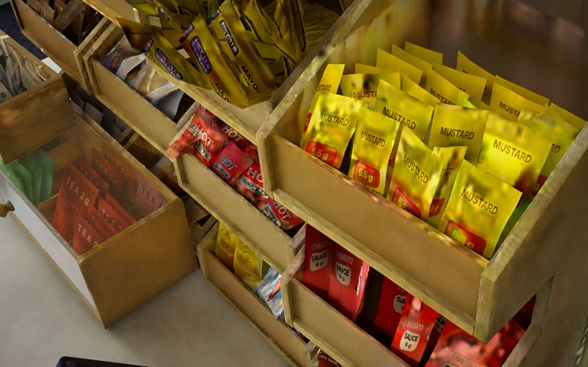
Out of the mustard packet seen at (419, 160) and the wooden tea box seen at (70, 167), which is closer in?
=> mustard packet
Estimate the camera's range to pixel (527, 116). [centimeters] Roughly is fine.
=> 40
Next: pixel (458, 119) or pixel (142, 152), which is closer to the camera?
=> pixel (458, 119)
